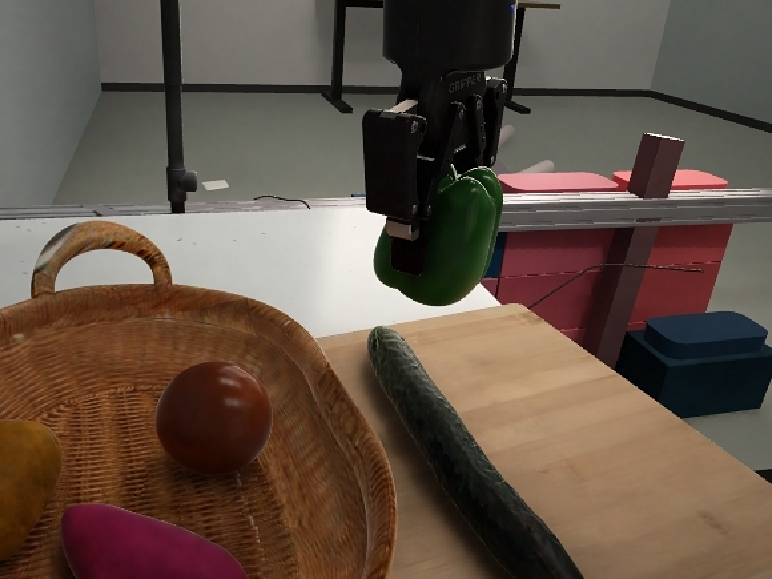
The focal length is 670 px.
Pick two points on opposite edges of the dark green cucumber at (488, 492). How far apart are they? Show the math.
Physical size ≈ 3.4 cm
Edges: (460, 515), (505, 480)
Size in pixels = √((505 - 460)² + (515 - 480)²) = 57 px
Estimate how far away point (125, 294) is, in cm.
51.0
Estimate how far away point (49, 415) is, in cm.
46.7
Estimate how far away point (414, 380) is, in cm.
49.0
